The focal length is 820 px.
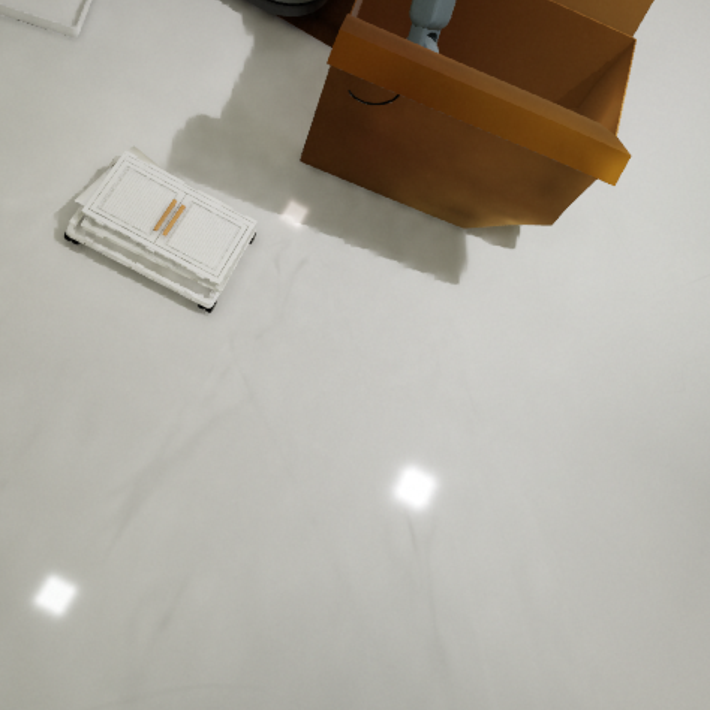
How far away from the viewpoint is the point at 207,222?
1985 millimetres

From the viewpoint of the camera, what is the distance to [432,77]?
5.602 ft

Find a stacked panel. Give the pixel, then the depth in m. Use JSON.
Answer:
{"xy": [93, 228], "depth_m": 1.930}

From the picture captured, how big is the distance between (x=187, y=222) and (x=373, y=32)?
623mm

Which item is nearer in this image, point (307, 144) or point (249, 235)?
point (249, 235)

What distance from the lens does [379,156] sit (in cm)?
211.8

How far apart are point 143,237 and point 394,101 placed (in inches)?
26.60

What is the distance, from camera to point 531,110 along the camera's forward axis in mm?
1738

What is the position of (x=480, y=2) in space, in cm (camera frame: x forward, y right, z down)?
(210.5, 32.4, -91.5)

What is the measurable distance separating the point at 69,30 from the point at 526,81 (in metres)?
1.25

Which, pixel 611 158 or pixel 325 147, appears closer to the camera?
pixel 611 158

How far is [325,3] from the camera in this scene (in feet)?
8.03

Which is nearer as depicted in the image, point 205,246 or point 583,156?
point 583,156

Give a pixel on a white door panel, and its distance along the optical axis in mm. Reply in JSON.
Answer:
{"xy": [147, 205], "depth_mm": 1959}

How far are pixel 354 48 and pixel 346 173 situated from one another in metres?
0.55

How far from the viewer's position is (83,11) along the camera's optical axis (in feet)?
7.17

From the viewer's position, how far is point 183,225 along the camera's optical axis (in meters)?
1.97

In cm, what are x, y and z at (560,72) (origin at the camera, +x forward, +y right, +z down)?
(223.2, 56.6, -77.7)

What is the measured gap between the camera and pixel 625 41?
6.821ft
